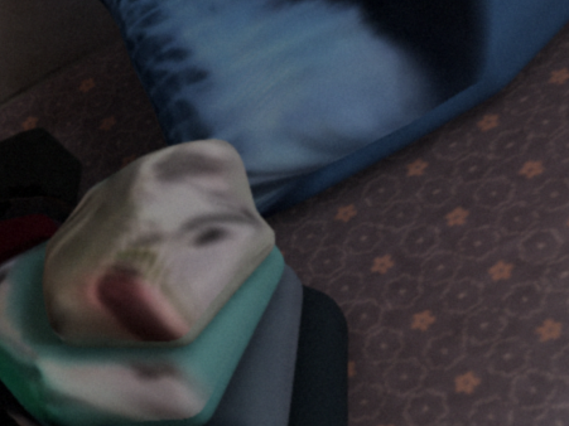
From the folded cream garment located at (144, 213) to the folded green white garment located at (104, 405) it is 0.20 meters.
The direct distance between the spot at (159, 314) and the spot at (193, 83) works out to 0.42 meters.
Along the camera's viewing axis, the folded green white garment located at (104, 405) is 1.31 meters out.
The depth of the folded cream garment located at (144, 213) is 1.40 meters.
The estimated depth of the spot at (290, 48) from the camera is 1.60 meters.
